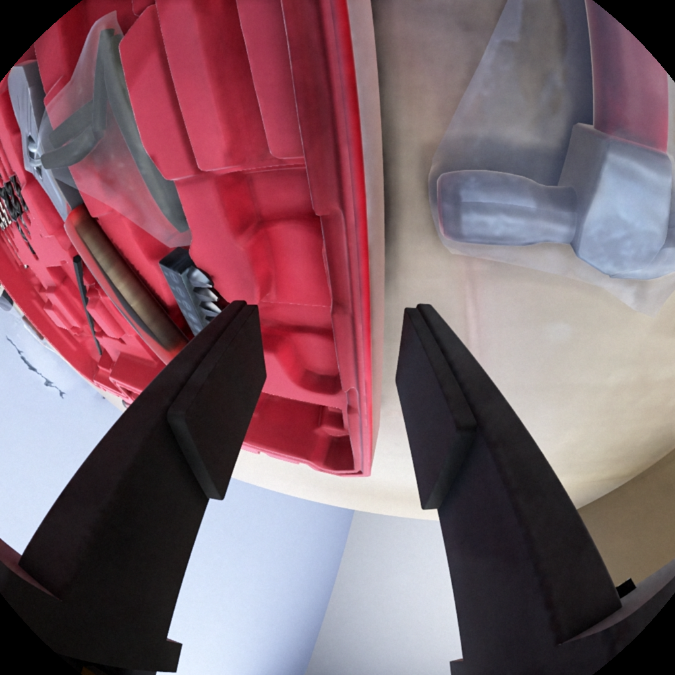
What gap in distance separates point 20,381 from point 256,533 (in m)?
1.227

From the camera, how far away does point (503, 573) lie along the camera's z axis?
20 millimetres

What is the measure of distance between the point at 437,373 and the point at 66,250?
173 mm

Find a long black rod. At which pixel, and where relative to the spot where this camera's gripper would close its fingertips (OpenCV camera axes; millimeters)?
(83, 289), offset (-145, -29, 47)

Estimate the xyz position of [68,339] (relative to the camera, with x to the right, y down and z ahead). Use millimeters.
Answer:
(-264, 2, 201)

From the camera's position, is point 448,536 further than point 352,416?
No

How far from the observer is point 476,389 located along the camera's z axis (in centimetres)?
3.9

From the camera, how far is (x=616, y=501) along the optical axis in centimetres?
22.2

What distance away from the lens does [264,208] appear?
0.078 metres

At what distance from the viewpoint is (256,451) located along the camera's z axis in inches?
6.98

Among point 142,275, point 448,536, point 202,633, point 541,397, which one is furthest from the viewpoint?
point 202,633

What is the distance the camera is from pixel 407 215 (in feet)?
0.266

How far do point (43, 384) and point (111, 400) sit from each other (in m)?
0.177

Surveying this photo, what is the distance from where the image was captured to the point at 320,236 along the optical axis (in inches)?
3.06

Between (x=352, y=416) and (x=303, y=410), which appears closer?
(x=352, y=416)

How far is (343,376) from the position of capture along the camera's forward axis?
0.074 m

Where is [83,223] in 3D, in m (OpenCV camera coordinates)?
(-0.095, -0.043, 0.073)

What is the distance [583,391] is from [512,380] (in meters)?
0.048
